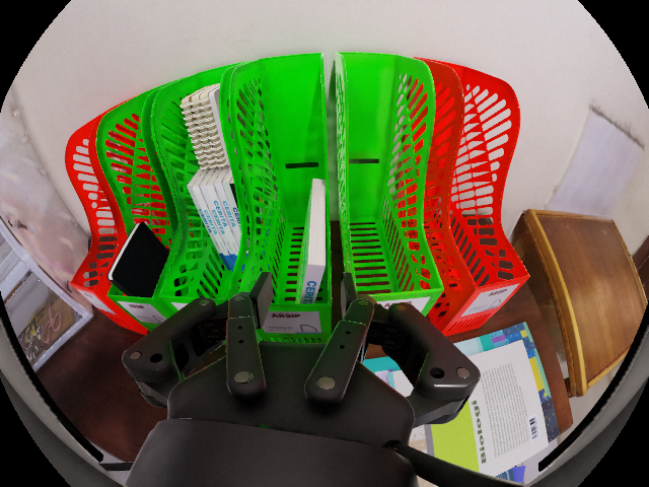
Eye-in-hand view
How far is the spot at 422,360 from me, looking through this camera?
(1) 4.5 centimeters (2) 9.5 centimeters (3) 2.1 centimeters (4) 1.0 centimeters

2

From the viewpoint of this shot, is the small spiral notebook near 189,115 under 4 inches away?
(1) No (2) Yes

1

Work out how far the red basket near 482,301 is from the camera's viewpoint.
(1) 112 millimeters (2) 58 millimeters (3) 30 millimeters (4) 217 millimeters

4

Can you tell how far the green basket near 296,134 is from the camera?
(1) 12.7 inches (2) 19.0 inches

1

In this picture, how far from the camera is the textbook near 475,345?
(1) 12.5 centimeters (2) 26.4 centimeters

2

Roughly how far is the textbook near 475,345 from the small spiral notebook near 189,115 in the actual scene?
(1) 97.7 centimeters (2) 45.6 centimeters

2

